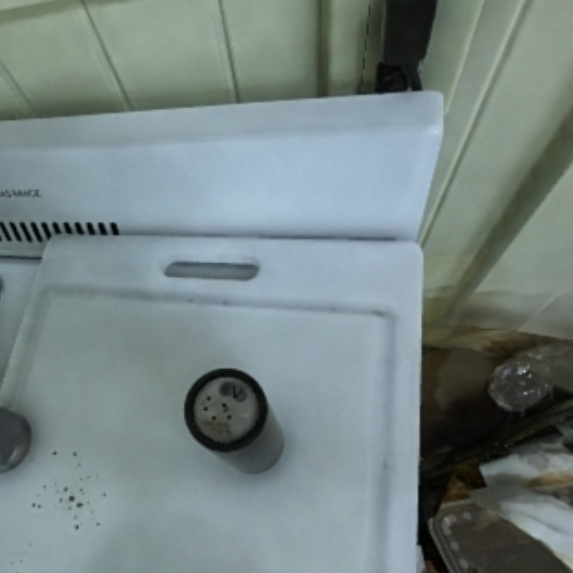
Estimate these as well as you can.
Question: Compute the depth of point (263, 562) in camera coordinates.
Answer: 248 millimeters

Question: Find the distance between point (119, 187) and the camera.
Answer: 336 millimeters

Question: At what distance from the camera does point (156, 427) appear?
Answer: 283 millimeters

Question: For this image, determine the depth of point (17, 132).
Answer: 328 millimeters

Question: Any idea how far point (458, 254) is from point (119, 187)?
Answer: 375 millimeters

Question: quick q: point (77, 121) farther from cam than point (458, 254)?
Answer: No

Question: Report the depth value at point (559, 225).
Answer: 465 millimeters

